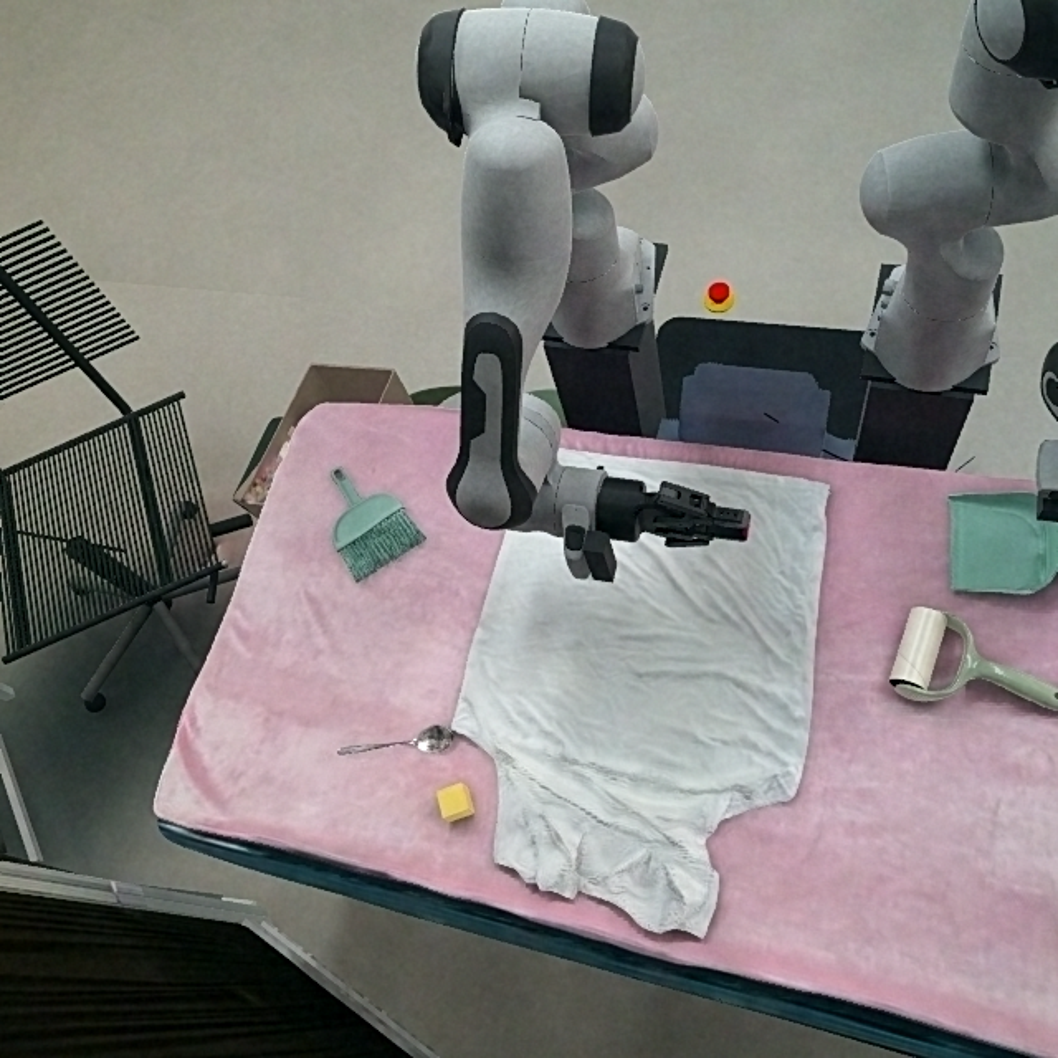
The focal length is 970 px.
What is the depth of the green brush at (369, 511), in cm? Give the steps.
Physical span ≈ 11.0 cm
Edge pixels: (332, 534), (394, 496)
Span in pixels = √((394 - 332)² + (534 - 496)²) = 73 px
Distance from the camera = focal length × physical span / span in pixels = 970 × 11.0 / 73 = 146.2 cm
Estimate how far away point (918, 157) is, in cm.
106.6
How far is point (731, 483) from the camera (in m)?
1.369
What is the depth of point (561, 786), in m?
1.237
